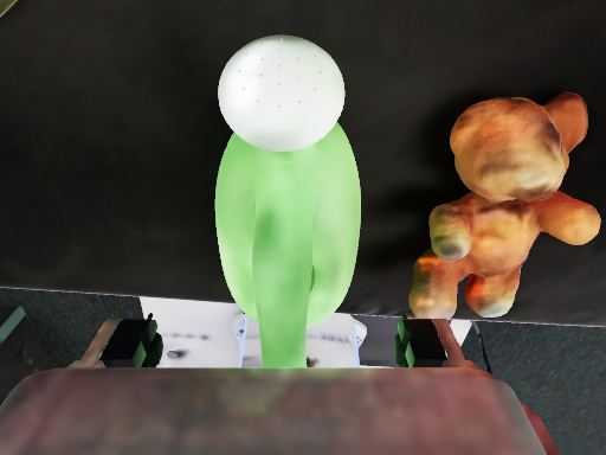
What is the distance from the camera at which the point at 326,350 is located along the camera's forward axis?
0.404 meters

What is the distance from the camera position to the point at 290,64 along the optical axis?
0.094 m

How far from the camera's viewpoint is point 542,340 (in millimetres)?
1167

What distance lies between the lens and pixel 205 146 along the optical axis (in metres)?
0.209

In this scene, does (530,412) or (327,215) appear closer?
(530,412)

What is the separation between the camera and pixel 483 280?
21.9cm

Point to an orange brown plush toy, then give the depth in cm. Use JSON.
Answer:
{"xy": [527, 138], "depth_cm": 16.2}

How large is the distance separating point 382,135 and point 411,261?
0.327 feet

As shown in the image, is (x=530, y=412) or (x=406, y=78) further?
(x=406, y=78)

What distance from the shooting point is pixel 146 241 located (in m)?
0.248

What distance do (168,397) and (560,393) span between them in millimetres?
1740

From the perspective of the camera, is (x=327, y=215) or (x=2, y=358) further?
(x=2, y=358)

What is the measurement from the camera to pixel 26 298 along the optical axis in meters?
1.064

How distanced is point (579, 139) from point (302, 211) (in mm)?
167

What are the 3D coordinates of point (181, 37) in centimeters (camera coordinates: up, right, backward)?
(9.5, -6.1, -17.7)

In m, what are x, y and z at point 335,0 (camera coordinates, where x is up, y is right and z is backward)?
(0.108, 0.016, -0.168)

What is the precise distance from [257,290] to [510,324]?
1249mm

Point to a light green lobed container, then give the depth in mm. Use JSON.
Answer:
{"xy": [282, 212], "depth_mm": 115}

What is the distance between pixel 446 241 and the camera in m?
0.186
